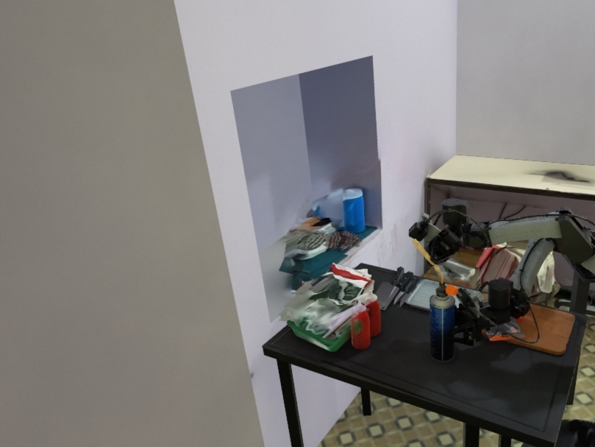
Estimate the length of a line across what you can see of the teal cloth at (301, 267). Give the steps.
Real size ≈ 22.5 cm
Edges: (281, 271), (339, 261)
Size in the image = √((339 - 281)² + (271 - 261)²) = 59 px
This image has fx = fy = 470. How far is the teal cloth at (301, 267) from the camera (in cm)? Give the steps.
Depth = focal length · real size / size in the image = 470 · 22.5 / 59 = 179.2 cm
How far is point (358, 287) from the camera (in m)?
1.48
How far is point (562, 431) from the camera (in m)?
1.38
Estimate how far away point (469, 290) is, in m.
1.58
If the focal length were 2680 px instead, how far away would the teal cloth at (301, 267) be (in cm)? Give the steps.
Depth = focal length · real size / size in the image = 2680 · 22.5 / 59 = 1022.0 cm
